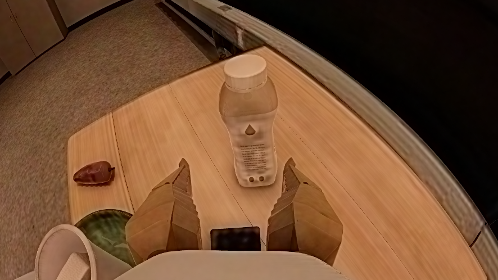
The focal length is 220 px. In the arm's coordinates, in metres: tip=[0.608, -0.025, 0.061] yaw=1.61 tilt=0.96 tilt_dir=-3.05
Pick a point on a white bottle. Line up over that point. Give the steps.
White bottle: pixel (249, 116)
Going straight down, the gripper lands at: (246, 223)
Gap right in the image ≈ 0.010 m
Gap up in the image ≈ 0.059 m
Image right, in the arm's axes = (cos(yaw), sin(yaw)) = (cos(1.61), sin(1.61)) = (-0.039, 0.999)
Image up, in the arm's axes = (-sin(yaw), cos(yaw)) = (-0.999, -0.039)
Move = gap right × image right + gap up × image up = 0.010 × (-0.039, 0.999) + 0.059 × (-0.999, -0.039) = (-0.059, 0.008) m
Target = tip + move = (0.608, -0.025) + (-0.059, 0.008) = (0.549, -0.017) m
Length of the move = √((-0.059)² + 0.008²) = 0.060 m
Already lined up (within 0.02 m)? 0.060 ≥ 0.02, so no
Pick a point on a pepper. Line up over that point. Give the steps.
Pepper: pixel (98, 169)
Going straight down, the gripper lands at: (246, 223)
Gap right in the image ≈ -0.260 m
Gap up in the image ≈ 0.071 m
Image right, in the arm's axes = (cos(yaw), sin(yaw)) = (cos(1.61), sin(1.61)) = (-0.039, 0.999)
Image up, in the arm's axes = (-sin(yaw), cos(yaw)) = (-0.999, -0.039)
Move = gap right × image right + gap up × image up = -0.260 × (-0.039, 0.999) + 0.071 × (-0.999, -0.039) = (-0.061, -0.263) m
Target = tip + move = (0.608, -0.025) + (-0.061, -0.263) = (0.547, -0.288) m
Length of the move = √((-0.061)² + (-0.263)²) = 0.270 m
Already lined up (within 0.02 m)? 0.270 ≥ 0.02, so no
